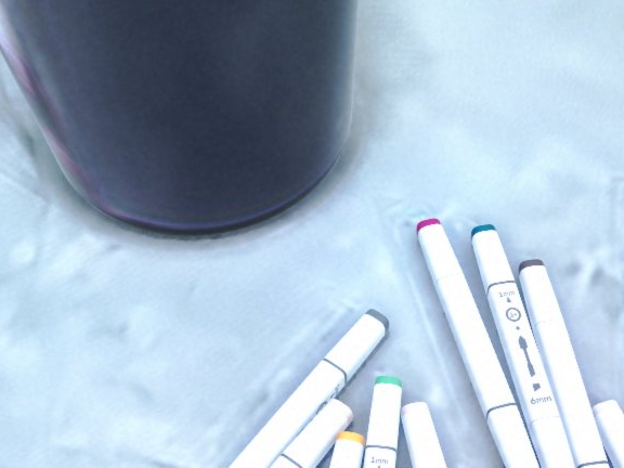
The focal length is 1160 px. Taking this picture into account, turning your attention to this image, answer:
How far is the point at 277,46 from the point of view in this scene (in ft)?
1.707

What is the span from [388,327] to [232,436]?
9.3 centimetres

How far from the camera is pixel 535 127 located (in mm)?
657

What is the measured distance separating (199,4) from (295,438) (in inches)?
7.95

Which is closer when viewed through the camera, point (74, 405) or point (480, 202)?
point (74, 405)

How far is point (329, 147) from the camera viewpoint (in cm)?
61.7

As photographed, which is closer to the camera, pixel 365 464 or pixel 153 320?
pixel 365 464

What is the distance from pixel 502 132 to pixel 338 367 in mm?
186

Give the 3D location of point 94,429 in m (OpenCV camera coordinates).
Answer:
(-0.104, 0.093, 0.552)

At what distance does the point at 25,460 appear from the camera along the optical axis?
54.4 cm

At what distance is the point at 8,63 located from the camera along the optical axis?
0.558 metres

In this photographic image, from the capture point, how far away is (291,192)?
613 mm

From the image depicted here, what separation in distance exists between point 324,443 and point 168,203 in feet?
0.489

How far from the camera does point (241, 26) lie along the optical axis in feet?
1.633

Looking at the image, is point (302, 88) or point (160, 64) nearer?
point (160, 64)

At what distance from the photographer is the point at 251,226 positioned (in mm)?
621

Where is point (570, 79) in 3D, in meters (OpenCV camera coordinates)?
(0.152, -0.091, 0.678)
